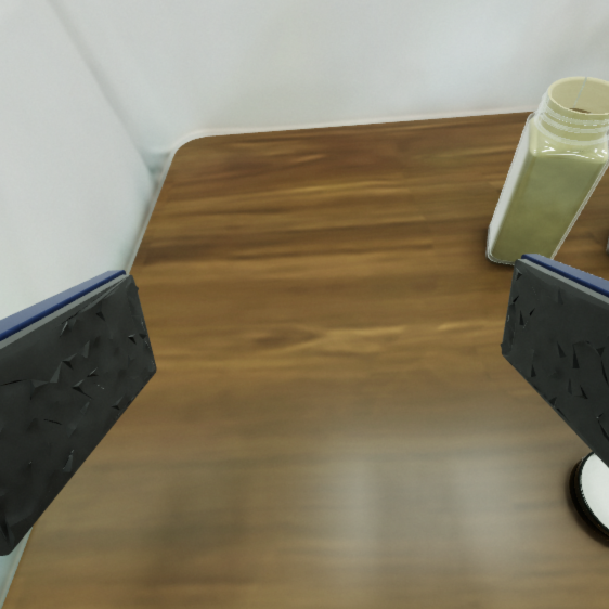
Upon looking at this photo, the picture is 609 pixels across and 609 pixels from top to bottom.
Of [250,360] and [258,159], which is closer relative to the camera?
[250,360]

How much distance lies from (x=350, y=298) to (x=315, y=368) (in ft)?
0.18

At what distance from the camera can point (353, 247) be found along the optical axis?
27.2cm

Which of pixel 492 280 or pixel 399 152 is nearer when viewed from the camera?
pixel 492 280

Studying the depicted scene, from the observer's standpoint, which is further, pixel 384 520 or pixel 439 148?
pixel 439 148

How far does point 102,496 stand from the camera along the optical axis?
0.645 ft

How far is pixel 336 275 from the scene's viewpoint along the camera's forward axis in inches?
10.21

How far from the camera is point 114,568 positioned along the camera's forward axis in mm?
176

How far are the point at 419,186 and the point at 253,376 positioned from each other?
19.8 cm

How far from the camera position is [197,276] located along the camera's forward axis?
0.28 metres

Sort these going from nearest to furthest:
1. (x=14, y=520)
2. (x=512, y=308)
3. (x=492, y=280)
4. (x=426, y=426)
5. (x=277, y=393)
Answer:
(x=14, y=520)
(x=512, y=308)
(x=426, y=426)
(x=277, y=393)
(x=492, y=280)

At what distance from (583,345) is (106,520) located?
216 mm

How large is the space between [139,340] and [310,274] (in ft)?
0.59

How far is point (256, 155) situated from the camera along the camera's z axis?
1.160 ft

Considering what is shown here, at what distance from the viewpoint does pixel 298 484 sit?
0.18 meters

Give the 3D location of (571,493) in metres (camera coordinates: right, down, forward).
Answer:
(0.125, 0.088, 0.159)

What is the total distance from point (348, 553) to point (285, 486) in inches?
1.66

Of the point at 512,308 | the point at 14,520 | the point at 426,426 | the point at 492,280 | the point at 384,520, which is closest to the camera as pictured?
the point at 14,520

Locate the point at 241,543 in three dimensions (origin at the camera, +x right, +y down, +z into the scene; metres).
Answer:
(-0.028, 0.111, 0.173)

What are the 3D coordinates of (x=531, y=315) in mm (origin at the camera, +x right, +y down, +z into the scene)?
(50, 2, 78)

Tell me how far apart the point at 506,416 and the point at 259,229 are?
0.693ft

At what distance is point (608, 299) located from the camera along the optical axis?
5.7 cm

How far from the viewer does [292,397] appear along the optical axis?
0.21 m
